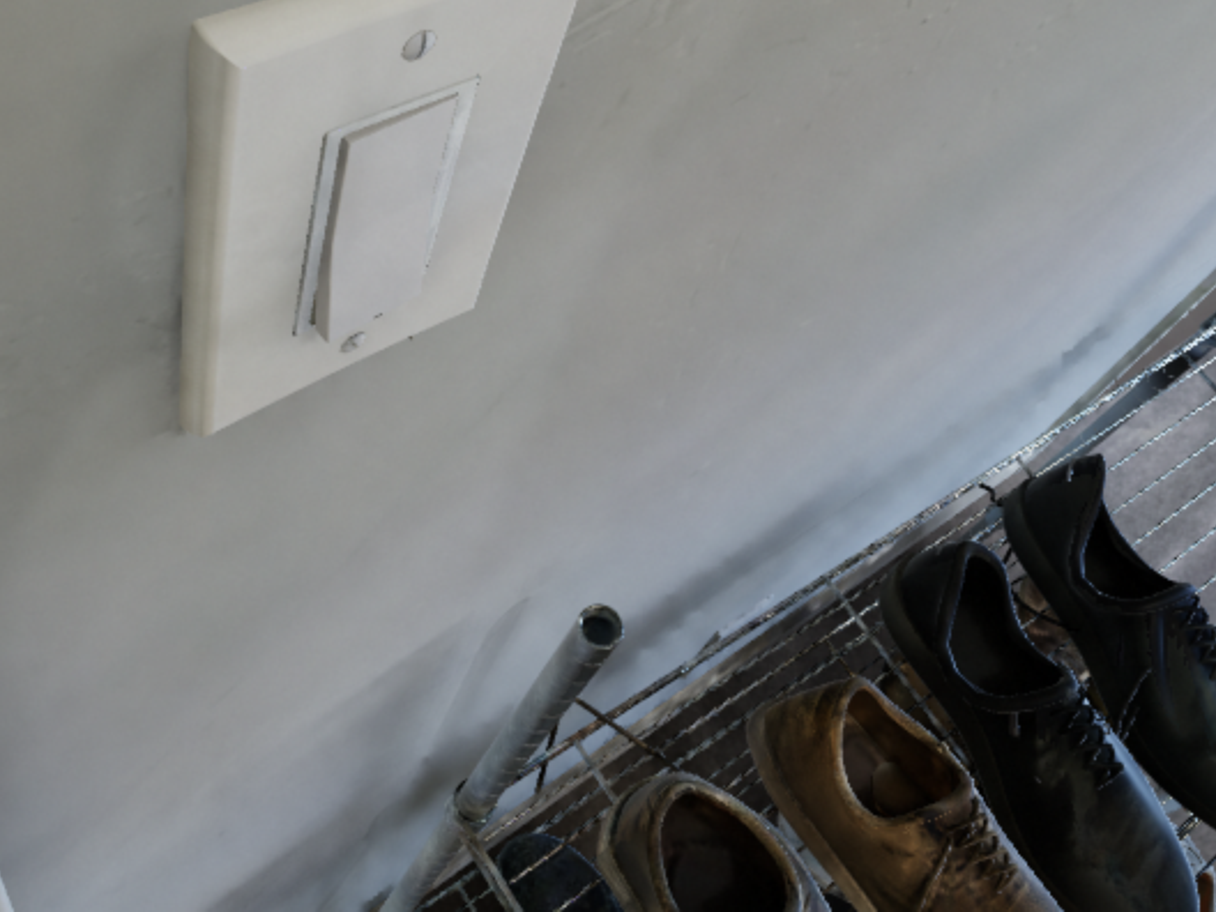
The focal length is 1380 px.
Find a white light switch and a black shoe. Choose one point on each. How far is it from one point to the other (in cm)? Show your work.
White light switch: at (487, 28), depth ≈ 25.1 cm
Black shoe: at (1145, 689), depth ≈ 100.7 cm
Gap in the image plane ≈ 50.0 cm
Depth gap = 100.7 - 25.1 = 75.6 cm
Total distance = √(gap in the image plane² + depth gap²) = √(50.0² + 75.6²) = 90.6 cm
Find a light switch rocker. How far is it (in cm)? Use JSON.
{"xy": [378, 229], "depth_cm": 28.0}
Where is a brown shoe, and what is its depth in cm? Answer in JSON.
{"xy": [701, 841], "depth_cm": 87.3}
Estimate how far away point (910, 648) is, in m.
1.01
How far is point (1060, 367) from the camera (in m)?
1.36
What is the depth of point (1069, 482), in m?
1.05
